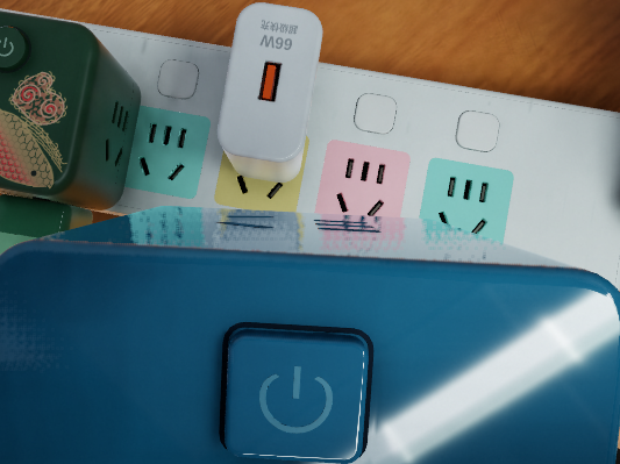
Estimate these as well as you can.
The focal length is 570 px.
In the real world, the longest dimension of the white charger plug @ (246, 135) is about 6.4 cm.
The width of the white charger plug @ (246, 135) is 2.8 cm.
